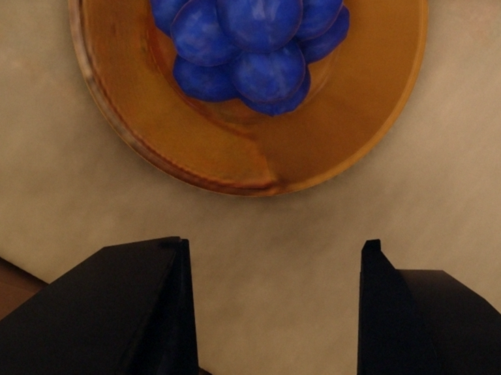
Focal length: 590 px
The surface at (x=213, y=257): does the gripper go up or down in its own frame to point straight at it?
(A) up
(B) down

(B)

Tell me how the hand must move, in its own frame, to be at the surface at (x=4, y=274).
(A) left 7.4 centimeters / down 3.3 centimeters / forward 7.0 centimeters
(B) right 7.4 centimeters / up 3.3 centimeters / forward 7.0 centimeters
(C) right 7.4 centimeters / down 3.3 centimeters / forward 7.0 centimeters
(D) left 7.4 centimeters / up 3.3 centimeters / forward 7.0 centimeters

(A)

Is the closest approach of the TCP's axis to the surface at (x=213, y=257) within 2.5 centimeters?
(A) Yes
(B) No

(B)

